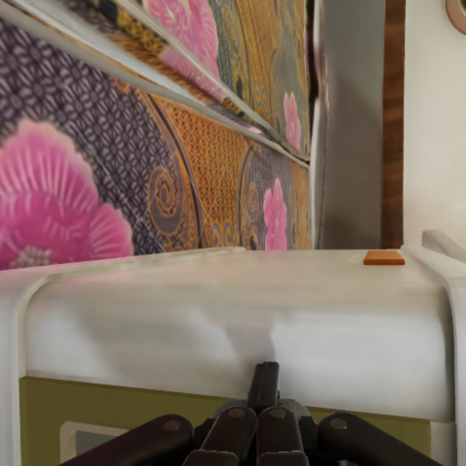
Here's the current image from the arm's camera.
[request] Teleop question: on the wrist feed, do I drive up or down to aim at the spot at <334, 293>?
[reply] up
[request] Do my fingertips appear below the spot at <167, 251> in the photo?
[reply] yes
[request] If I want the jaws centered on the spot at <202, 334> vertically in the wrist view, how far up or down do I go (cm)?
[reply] 1.7 centimetres up
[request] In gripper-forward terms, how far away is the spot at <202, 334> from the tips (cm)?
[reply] about 1.4 centimetres
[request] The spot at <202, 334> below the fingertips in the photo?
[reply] no
